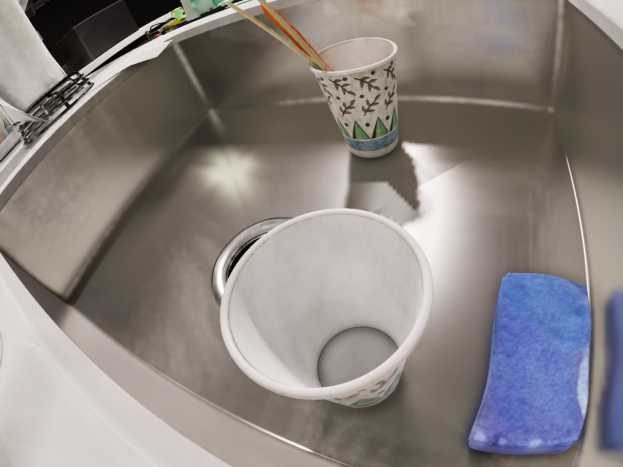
**Distance between the point at (493, 211) and the black wire paper towel holder at pixel (58, 95) please
A: 15 cm
B: 58 cm
C: 29 cm**
B: 58 cm

**The blue sponge at pixel (526, 348) nearer to the lens than the pale stick at pixel (312, 54)?
A: No
B: Yes**
B: Yes

**Looking at this photo, what's the depth of the black wire paper towel holder at pixel (58, 95)?
A: 140 cm
B: 17 cm
C: 70 cm
D: 34 cm**
D: 34 cm

**Out of the point at (281, 342) and the wooden stick at pixel (238, 9), which is closer in?
A: the point at (281, 342)
B: the wooden stick at pixel (238, 9)**
A: the point at (281, 342)

**The paper cup at pixel (306, 283) closer than the point at (493, 211)?
A: No
B: Yes**
B: Yes

